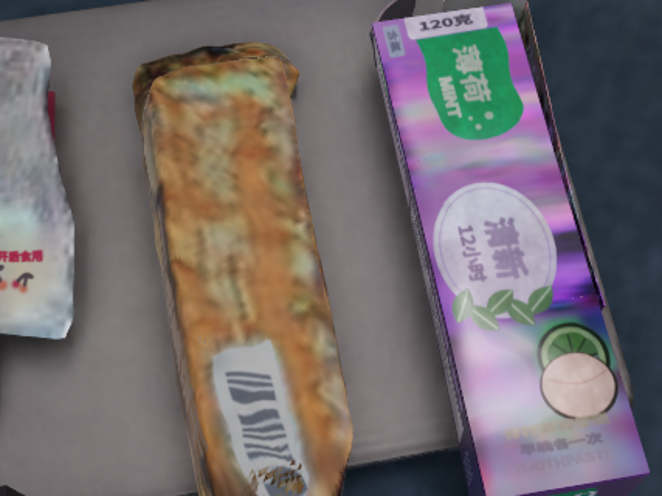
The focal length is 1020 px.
depth at the golden orange snack package seen at 214,134 (centimeters): 37
distance camera to the purple carton seen at 467,146 (centimeters): 37
dist the golden orange snack package seen at 214,134 to the purple carton seen at 467,146 (centimeters): 9
lens-to-point at 304,396 distance (centimeters): 34
camera depth of the point at 424,152 (centimeters): 37
true distance the point at 513,113 to the point at 562,206 (centimeters): 4
